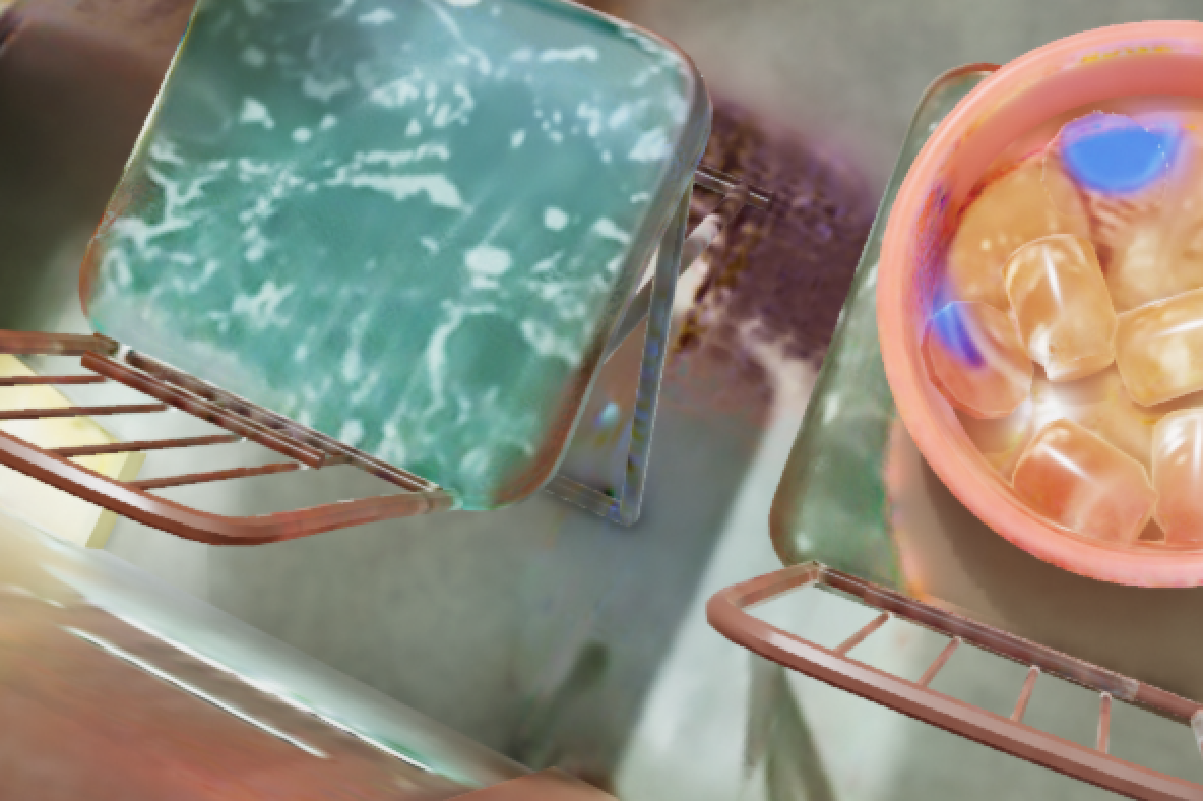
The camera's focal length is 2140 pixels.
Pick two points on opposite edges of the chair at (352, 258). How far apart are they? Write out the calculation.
Actual span ≈ 46.1 cm
Opposite edges: (126, 163), (660, 389)
Apparent span = √((660 − 126)² + (389 − 163)²) = 580 px
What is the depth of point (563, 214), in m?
1.482
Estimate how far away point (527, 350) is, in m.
1.477
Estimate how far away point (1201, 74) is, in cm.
135.3
